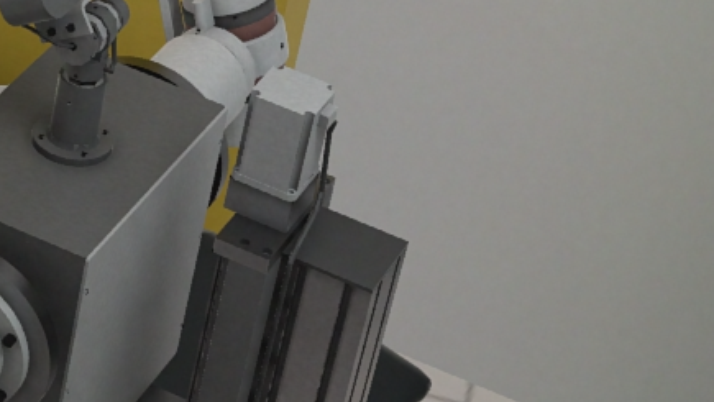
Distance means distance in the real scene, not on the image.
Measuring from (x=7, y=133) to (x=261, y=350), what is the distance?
276 millimetres

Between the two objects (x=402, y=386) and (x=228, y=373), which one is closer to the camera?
(x=228, y=373)

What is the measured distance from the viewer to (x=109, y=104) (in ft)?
7.998

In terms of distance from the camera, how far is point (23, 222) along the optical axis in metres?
2.279

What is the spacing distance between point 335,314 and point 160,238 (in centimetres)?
19.7

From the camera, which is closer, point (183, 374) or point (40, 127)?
point (40, 127)

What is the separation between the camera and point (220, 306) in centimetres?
231.3

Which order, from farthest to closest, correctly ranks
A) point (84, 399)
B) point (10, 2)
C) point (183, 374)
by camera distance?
1. point (183, 374)
2. point (84, 399)
3. point (10, 2)

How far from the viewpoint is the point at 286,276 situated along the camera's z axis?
2300mm

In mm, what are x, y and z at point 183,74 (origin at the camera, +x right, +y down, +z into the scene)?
(-156, -113, 2586)

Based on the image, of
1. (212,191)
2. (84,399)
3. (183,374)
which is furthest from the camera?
(183,374)

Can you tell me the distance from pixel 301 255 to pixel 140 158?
174mm

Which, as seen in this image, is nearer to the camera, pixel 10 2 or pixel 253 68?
pixel 10 2

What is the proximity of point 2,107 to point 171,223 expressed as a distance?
17.4 cm

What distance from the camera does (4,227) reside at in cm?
227.4

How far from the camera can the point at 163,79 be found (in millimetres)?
2513

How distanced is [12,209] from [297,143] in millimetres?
235

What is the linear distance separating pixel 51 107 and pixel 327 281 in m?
0.297

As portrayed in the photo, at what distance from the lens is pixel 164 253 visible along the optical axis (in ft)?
8.064

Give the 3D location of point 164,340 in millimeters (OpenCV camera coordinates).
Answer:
(-171, 124, 2569)

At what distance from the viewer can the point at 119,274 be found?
2.351m

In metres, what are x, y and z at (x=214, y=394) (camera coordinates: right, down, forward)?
(-0.117, 0.158, 2.360)

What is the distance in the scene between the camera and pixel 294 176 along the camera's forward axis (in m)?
2.286
